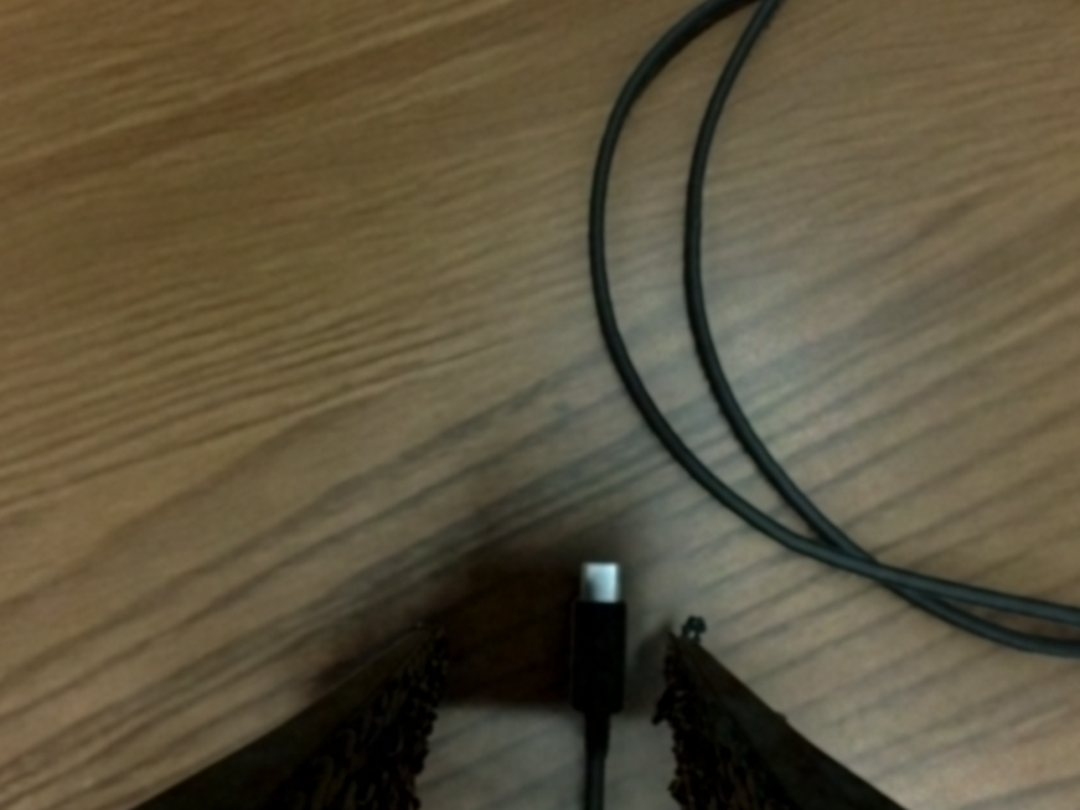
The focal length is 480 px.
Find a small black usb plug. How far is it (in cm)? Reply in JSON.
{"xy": [597, 629], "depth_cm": 10.0}
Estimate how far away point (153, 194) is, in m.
0.122
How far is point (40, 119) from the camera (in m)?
0.126
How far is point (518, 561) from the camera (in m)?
0.109
